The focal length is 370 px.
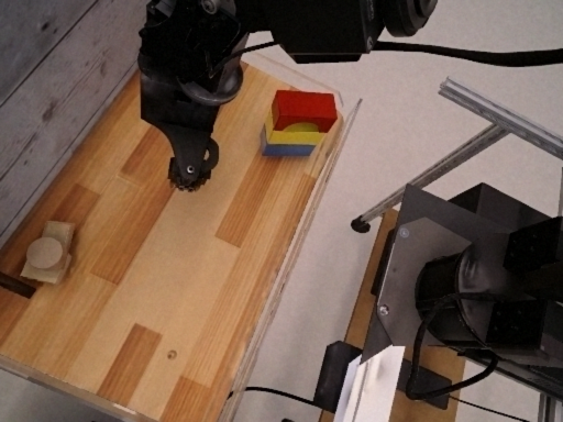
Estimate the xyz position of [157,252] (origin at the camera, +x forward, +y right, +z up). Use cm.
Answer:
(37.0, -12.4, -4.1)

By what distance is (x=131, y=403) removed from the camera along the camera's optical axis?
32.4cm

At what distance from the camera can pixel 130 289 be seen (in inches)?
13.90

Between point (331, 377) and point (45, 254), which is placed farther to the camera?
point (331, 377)

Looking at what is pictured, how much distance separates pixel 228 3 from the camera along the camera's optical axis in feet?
0.489

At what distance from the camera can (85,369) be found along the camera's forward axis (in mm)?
324

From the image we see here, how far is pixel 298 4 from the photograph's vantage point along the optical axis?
0.115m

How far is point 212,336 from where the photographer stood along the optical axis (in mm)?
357

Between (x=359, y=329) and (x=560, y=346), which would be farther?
(x=359, y=329)

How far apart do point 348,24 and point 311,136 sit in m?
0.288

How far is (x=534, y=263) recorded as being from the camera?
0.278 meters

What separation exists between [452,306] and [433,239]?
9.3cm

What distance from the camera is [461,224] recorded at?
0.399 metres

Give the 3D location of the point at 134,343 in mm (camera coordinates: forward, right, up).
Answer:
(339, -135, -122)

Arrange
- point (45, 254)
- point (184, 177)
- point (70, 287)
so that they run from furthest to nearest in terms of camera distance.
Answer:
point (70, 287)
point (45, 254)
point (184, 177)

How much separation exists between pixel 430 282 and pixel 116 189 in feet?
1.066

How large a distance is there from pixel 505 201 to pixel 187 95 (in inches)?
21.99
